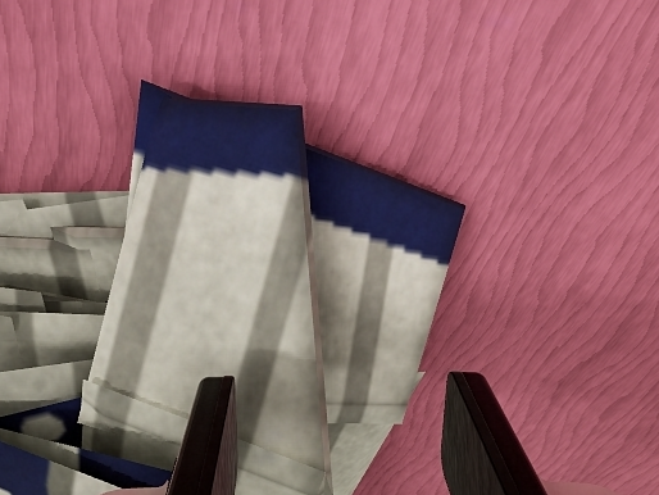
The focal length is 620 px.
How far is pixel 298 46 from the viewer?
0.424ft

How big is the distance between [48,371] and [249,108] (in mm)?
69

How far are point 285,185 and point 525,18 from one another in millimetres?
59

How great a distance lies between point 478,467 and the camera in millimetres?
97

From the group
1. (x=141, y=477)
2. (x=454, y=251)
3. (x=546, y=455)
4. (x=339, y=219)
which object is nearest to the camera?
(x=141, y=477)

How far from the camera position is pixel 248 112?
0.396 feet

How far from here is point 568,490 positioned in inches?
3.53

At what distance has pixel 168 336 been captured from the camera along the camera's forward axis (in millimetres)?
125

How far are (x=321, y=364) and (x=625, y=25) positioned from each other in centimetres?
9.3

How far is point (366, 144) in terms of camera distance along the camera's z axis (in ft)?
0.474

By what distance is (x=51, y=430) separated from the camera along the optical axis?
13.1 centimetres

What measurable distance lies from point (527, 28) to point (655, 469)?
0.603 feet

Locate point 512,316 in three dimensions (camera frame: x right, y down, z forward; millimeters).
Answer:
(52, 20, 182)

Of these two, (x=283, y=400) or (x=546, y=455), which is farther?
(x=546, y=455)

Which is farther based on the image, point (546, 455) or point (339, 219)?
point (546, 455)

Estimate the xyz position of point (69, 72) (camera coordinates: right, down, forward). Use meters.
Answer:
(-0.056, -0.038, 0.131)

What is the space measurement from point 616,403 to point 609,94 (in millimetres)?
115

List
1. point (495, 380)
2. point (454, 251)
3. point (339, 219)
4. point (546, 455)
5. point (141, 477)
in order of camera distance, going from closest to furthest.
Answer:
point (141, 477), point (339, 219), point (454, 251), point (495, 380), point (546, 455)

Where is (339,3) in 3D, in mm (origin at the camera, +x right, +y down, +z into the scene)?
(2, -49, 124)

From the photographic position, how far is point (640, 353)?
0.194m

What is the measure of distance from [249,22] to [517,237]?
0.285 feet

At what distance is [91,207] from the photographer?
144mm

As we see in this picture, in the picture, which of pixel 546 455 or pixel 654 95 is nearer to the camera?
pixel 654 95
